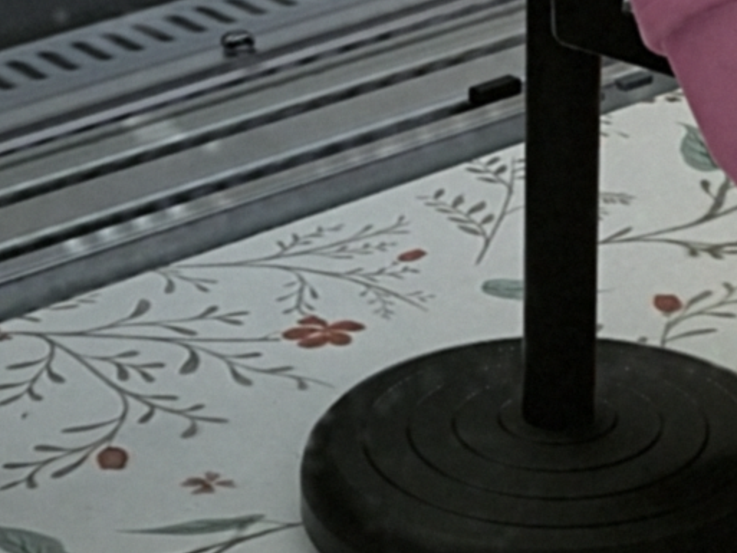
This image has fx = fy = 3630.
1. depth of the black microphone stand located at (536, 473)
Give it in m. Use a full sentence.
The black microphone stand located at (536, 473) lies at roughly 0.781 meters from the camera.
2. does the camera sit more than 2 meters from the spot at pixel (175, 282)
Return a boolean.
false
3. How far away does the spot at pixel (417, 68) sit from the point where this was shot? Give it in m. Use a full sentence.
By my estimate, the spot at pixel (417, 68) is 1.056 meters from the camera.
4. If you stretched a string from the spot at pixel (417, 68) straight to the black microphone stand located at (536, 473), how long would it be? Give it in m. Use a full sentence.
The spot at pixel (417, 68) and the black microphone stand located at (536, 473) sit about 0.294 meters from each other.
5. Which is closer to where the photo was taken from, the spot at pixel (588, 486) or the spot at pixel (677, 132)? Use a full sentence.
Out of the spot at pixel (588, 486) and the spot at pixel (677, 132), closest to the camera is the spot at pixel (588, 486).
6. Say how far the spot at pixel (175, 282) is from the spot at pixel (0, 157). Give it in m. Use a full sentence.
The distance of the spot at pixel (175, 282) from the spot at pixel (0, 157) is about 0.111 meters.
